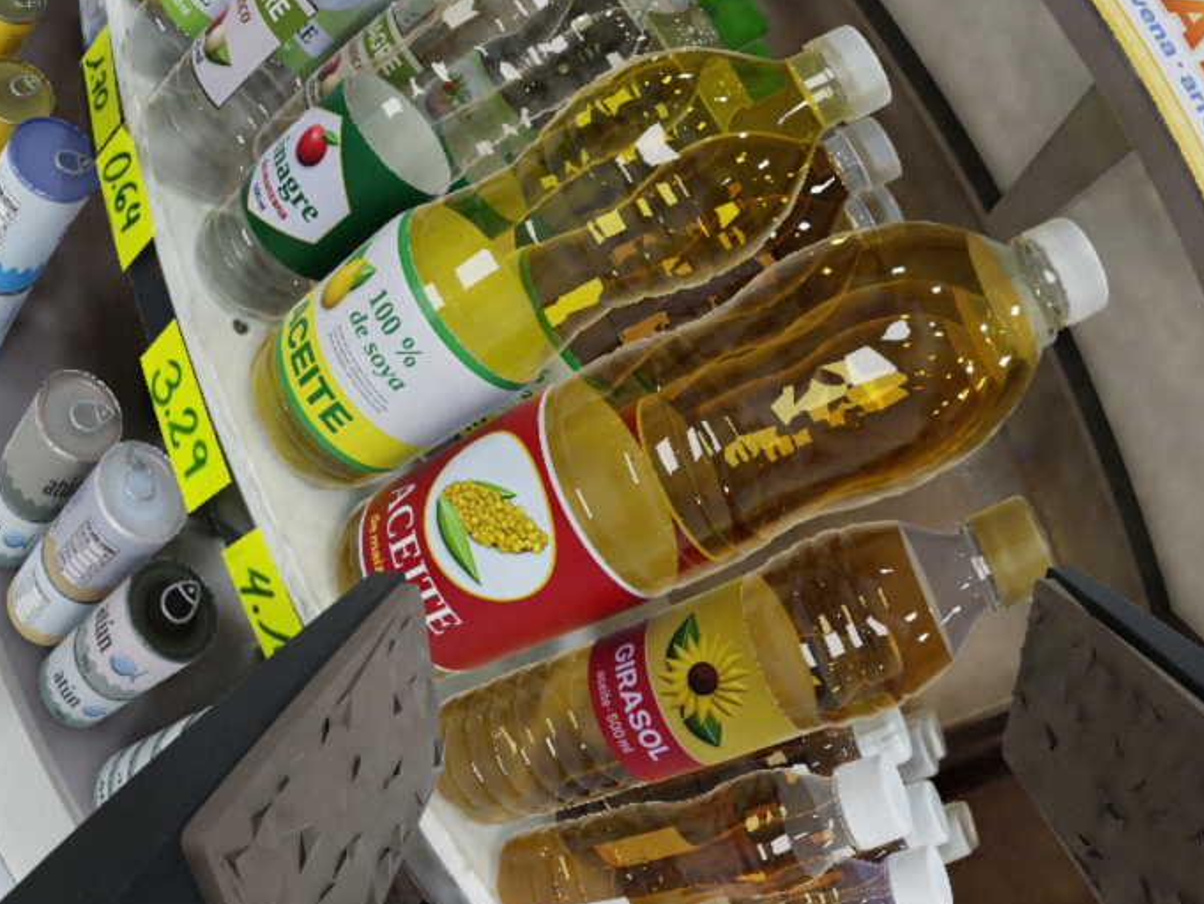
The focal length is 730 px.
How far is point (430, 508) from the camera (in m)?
0.227
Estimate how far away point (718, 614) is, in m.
0.215
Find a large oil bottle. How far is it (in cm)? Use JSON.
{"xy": [647, 480], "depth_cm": 20.0}
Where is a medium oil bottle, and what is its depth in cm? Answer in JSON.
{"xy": [409, 352], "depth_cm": 21.6}
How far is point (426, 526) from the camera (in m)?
0.226
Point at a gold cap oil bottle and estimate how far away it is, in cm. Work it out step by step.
Pixel: (679, 685)
Opposite edges: (678, 603), (745, 753)
Span in pixels = √((745 − 678)² + (753 − 603)²) = 164 px
Actual span ≈ 5.2 cm
Depth = focal length × actual span ÷ span in pixels = 730 × 5.2 ÷ 164 = 23.1 cm
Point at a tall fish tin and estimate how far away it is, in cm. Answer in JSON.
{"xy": [161, 643], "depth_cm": 31.3}
